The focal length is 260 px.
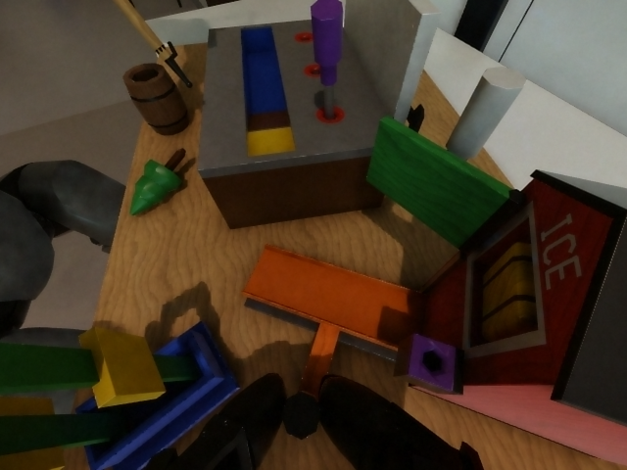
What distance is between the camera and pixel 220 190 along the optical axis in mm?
166

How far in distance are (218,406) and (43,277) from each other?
299 millimetres

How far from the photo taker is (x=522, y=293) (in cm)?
7.9

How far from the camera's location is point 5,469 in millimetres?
74

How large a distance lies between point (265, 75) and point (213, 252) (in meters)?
0.17

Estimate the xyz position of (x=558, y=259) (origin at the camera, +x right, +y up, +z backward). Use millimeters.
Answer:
(62, -6, -66)

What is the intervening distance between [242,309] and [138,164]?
0.18m

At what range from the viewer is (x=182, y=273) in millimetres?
187

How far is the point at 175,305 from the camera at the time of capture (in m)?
0.17

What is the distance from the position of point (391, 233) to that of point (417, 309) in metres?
0.07

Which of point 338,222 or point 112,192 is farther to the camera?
point 112,192

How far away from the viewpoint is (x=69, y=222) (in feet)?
1.14

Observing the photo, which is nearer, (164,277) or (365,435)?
(365,435)

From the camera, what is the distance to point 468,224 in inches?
4.16

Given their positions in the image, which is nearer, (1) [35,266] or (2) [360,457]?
(2) [360,457]

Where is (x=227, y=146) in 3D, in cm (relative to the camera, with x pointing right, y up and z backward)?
(-5.3, 5.5, -15.9)

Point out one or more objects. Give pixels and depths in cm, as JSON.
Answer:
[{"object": "fir", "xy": [149, 189], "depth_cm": 20.3}, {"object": "barrel", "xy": [142, 87], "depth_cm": 22.2}, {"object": "peg", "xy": [332, 32], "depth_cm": 11.6}]

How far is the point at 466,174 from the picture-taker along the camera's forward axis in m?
0.09
